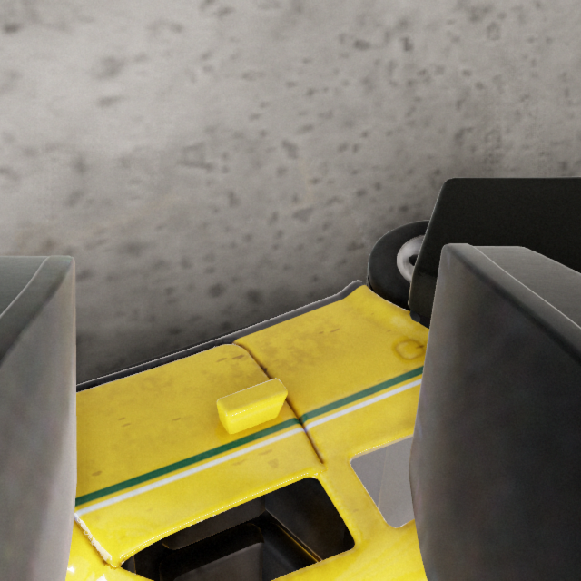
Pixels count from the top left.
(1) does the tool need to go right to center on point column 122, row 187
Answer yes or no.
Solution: No.
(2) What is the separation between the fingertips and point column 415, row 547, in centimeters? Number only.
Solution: 3.0
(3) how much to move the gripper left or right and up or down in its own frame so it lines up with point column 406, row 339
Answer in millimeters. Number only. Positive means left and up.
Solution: (-18, -14)
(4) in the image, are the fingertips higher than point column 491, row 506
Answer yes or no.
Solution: Yes.
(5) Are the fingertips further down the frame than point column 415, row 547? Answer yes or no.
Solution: No.
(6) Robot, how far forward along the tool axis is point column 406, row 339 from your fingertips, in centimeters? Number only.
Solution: 2.7
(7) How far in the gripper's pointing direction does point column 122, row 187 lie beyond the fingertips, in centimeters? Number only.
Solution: 4.8
